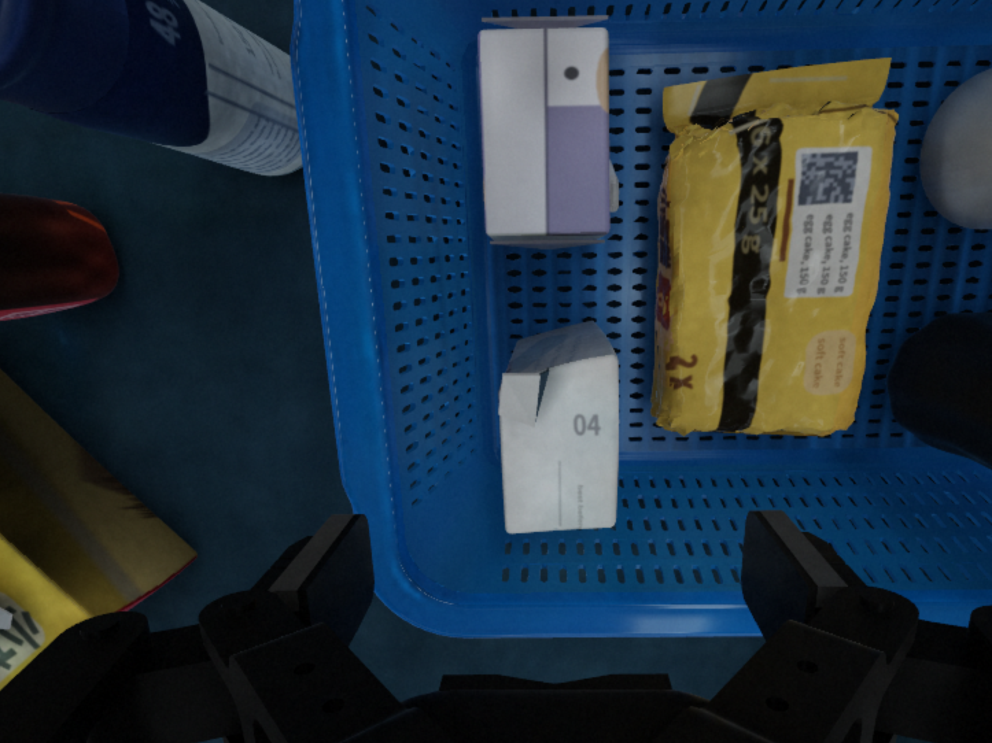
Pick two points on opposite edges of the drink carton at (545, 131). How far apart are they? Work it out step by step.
True span ≈ 4.1 cm
Edge pixels: (481, 135), (609, 129)
Apparent span = √((609 - 481)² + (135 - 129)²) = 128 px
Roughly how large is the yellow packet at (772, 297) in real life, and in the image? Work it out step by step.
True span ≈ 14.7 cm
Edge pixels: (768, 434), (781, 68)
Apparent span = √((781 - 768)² + (434 - 68)²) = 366 px
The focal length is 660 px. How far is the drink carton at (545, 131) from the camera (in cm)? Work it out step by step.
Depth = focal length × true span / apparent span = 660 × 4.1 / 128 = 21.1 cm
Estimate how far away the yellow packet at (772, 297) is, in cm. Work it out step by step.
Depth = focal length × true span / apparent span = 660 × 14.7 / 366 = 26.5 cm
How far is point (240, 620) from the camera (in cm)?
10.1
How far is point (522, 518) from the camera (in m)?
0.233
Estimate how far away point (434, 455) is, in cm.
27.4
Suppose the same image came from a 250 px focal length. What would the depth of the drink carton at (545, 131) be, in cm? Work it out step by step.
Depth = focal length × true span / apparent span = 250 × 4.1 / 128 = 8.0 cm
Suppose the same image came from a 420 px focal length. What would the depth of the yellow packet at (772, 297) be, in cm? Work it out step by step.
Depth = focal length × true span / apparent span = 420 × 14.7 / 366 = 16.9 cm
